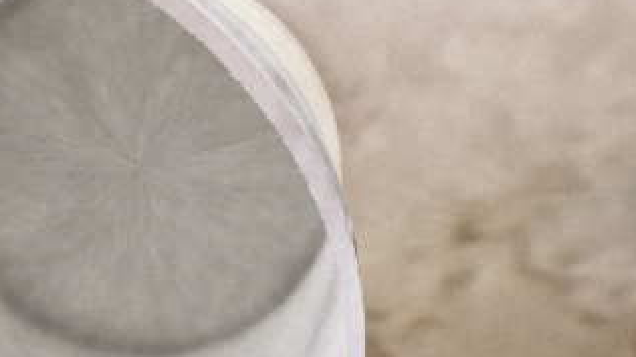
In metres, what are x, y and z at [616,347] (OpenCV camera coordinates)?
(0.150, 0.085, 0.444)

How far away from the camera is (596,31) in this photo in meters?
0.378

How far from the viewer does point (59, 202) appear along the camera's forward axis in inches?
15.35

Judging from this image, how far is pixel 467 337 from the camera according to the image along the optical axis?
0.423 meters

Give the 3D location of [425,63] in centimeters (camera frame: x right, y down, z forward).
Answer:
(4.5, -4.7, 38.1)

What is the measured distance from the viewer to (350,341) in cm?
17.8

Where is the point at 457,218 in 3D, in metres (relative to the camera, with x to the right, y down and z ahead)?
(0.061, 0.018, 0.398)

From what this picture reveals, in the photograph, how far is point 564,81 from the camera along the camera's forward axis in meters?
0.383

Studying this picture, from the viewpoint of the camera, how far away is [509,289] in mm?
414

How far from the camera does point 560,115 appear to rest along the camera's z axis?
0.387 metres

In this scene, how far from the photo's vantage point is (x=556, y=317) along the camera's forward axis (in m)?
0.425

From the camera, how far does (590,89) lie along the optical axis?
0.384 m
